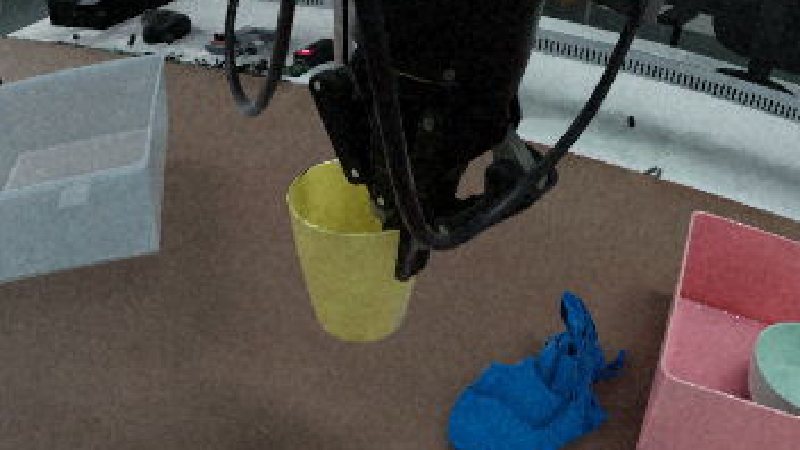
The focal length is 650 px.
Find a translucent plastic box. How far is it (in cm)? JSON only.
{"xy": [55, 146], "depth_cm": 75.3}
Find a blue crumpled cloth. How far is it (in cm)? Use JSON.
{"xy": [537, 426], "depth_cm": 49.5}
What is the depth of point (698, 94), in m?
1.171
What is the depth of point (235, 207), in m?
0.736
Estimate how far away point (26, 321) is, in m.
0.564
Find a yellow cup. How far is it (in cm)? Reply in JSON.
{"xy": [335, 221], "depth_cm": 38.4}
